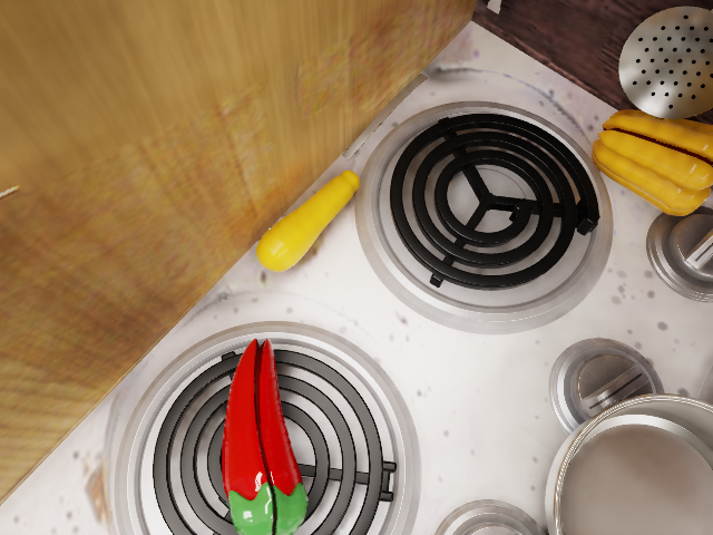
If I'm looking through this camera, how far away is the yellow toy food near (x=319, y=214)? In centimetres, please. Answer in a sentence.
From the lens, the yellow toy food near (x=319, y=214) is about 31.5 cm away.
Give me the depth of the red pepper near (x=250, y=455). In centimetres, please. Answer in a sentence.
The red pepper near (x=250, y=455) is at a depth of 24.0 cm.
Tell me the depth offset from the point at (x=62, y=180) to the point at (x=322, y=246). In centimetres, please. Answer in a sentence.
How much farther the point at (x=322, y=246) is than the point at (x=62, y=180) from the camera: 14.6 cm.
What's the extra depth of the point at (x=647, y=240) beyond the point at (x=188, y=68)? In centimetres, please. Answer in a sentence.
The point at (x=647, y=240) is farther from the camera than the point at (x=188, y=68) by 13.4 cm.
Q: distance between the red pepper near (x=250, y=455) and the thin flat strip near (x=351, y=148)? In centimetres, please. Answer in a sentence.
Between the red pepper near (x=250, y=455) and the thin flat strip near (x=351, y=148), the distance is 18.1 cm.
